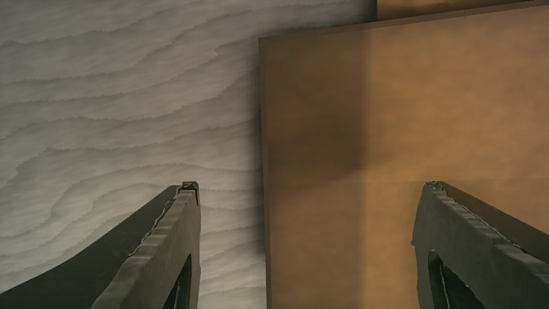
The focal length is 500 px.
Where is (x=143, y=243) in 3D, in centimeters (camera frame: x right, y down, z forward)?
(-1.7, 1.1, 6.5)

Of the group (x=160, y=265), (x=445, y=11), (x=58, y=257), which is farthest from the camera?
(x=58, y=257)

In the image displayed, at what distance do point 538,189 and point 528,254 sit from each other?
0.06m

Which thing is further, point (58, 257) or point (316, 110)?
point (58, 257)

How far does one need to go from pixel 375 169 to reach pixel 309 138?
1.7 centimetres

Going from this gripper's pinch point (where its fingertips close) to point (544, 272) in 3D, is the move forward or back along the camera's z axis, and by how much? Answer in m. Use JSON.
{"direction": "back", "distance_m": 0.043}

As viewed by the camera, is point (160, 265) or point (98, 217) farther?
point (98, 217)

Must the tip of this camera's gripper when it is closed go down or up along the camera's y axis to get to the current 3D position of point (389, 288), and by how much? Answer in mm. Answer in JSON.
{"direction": "down", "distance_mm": 21}

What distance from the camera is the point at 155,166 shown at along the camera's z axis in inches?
4.87

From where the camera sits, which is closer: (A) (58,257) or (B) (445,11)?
(B) (445,11)

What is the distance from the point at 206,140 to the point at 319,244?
37 mm

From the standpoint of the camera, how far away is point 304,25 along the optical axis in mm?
116

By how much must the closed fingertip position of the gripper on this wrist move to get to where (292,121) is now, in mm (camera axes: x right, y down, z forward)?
(-2, -18, 11)

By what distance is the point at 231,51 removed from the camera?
0.384ft

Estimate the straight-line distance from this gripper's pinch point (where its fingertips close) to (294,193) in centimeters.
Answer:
1.6

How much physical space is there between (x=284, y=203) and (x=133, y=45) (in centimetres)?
5.0

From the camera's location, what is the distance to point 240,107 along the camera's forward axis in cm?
12.1

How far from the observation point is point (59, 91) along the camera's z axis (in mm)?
118

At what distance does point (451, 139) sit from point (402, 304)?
0.04 meters

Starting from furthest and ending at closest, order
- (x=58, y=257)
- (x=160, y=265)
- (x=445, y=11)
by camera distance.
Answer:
(x=58, y=257)
(x=445, y=11)
(x=160, y=265)

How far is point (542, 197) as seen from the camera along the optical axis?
0.12m

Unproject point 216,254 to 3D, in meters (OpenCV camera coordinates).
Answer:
(-0.015, 0.026, 0.131)

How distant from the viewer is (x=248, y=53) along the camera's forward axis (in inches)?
4.62

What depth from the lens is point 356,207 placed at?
0.376ft

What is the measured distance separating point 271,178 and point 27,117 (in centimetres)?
6.0

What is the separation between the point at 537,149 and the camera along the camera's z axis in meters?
0.11

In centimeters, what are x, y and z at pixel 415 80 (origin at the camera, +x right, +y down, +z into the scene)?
(3.0, -1.6, 10.7)
